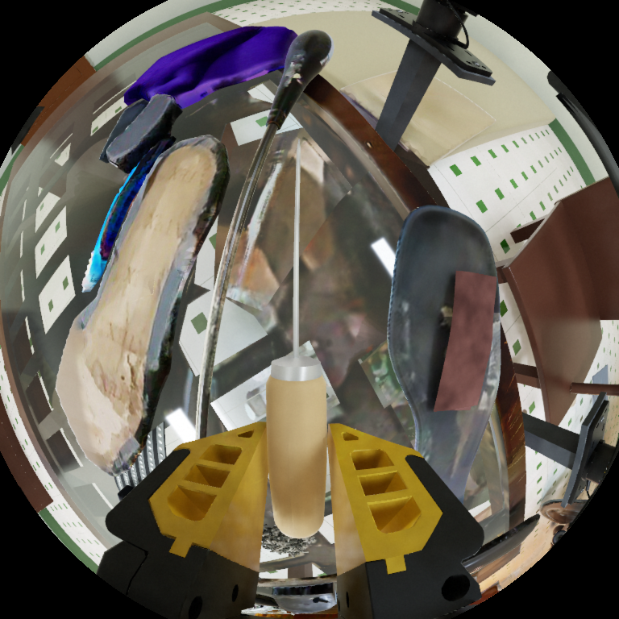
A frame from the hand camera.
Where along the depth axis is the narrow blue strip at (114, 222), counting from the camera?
Looks like 10.2 cm.
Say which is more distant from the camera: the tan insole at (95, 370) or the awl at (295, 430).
Probably the tan insole.
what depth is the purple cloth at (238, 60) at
About 10.0 cm from the camera.
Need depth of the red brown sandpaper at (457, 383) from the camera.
Approximately 10.0 cm.
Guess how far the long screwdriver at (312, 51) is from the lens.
9.3 cm from the camera.
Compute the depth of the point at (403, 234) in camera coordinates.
Roughly 9.5 cm.
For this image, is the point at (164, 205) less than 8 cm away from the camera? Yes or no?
no
